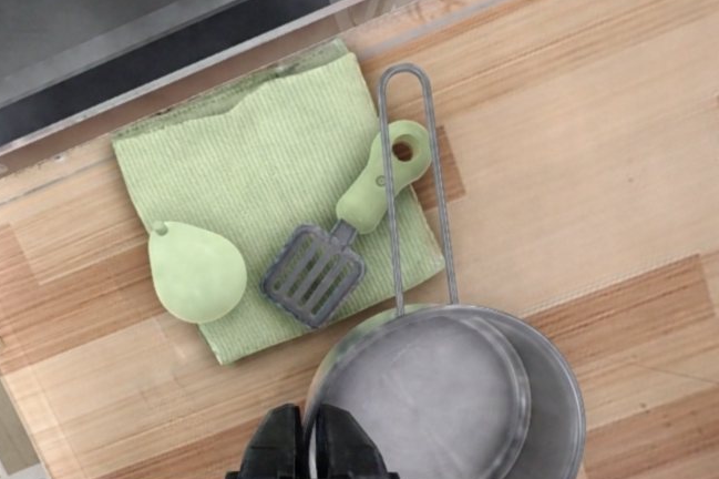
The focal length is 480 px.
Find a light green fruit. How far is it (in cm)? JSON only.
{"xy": [178, 251], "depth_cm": 16.6}
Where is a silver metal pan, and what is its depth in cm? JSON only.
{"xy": [437, 419], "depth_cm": 18.8}
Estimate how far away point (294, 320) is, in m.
0.205
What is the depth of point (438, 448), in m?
0.190
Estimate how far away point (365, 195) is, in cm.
18.2
